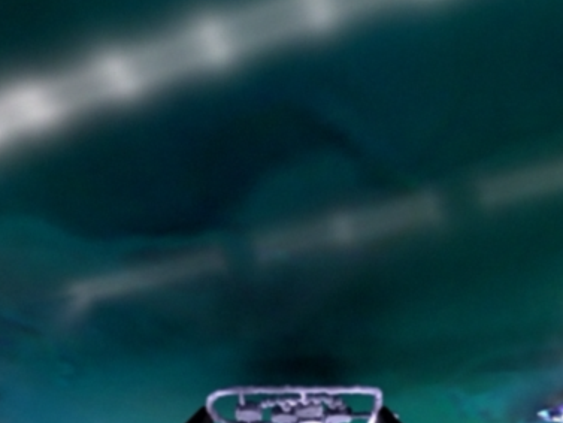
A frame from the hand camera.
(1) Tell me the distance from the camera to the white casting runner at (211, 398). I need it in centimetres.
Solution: 7.9 centimetres
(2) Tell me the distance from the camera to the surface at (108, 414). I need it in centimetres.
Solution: 11.6 centimetres
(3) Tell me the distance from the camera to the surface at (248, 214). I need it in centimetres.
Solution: 6.1 centimetres
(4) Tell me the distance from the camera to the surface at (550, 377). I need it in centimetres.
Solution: 9.4 centimetres
